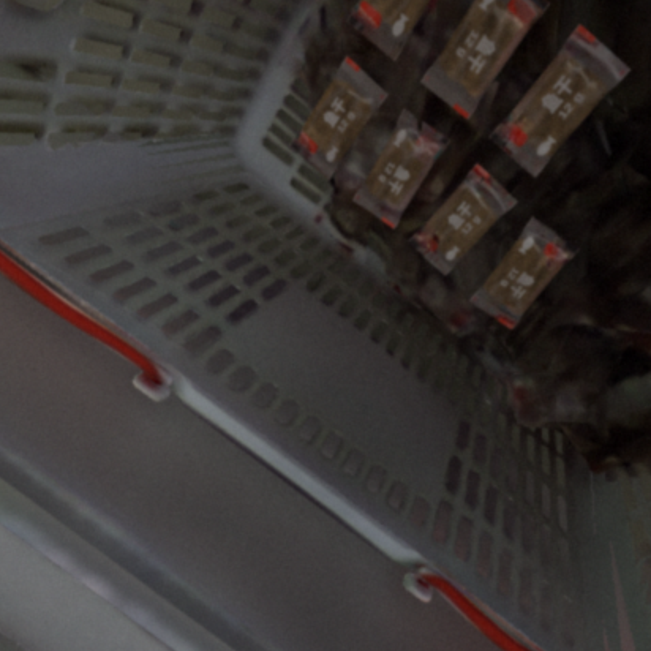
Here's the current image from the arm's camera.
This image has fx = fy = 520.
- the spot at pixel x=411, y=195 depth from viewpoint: 37.6 cm
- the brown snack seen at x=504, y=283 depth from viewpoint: 35.7 cm
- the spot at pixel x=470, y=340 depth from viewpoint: 41.9 cm
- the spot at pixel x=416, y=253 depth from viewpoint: 40.1 cm
